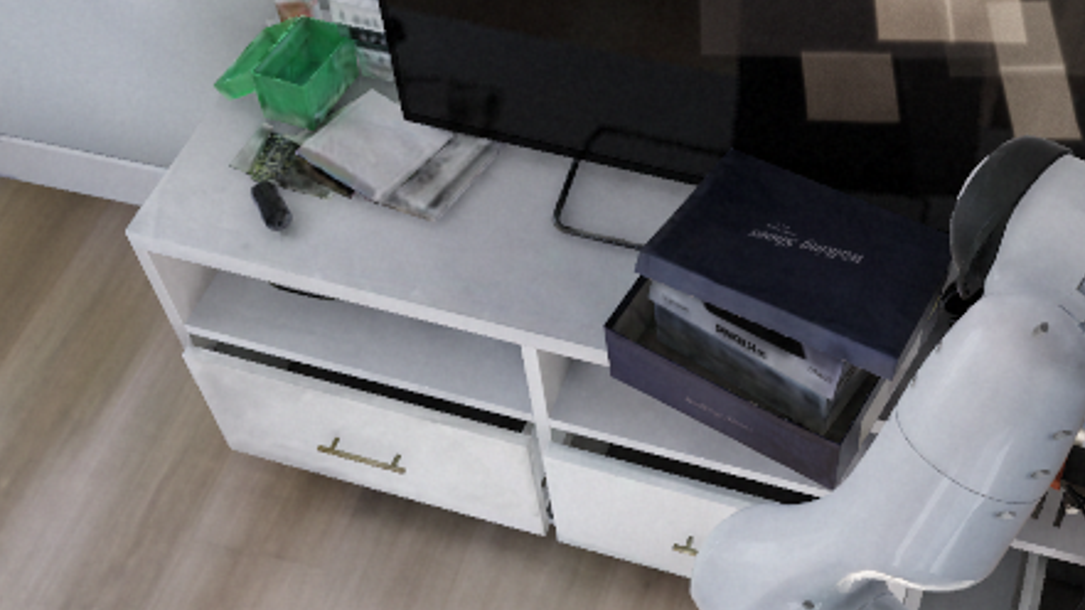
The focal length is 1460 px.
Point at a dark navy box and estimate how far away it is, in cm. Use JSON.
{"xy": [660, 375], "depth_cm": 168.5}
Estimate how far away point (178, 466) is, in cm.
236.8
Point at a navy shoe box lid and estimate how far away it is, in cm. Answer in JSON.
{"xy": [879, 296], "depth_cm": 164.0}
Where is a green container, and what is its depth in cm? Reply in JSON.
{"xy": [281, 62], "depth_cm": 199.2}
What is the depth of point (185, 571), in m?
2.254
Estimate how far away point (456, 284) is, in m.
1.845
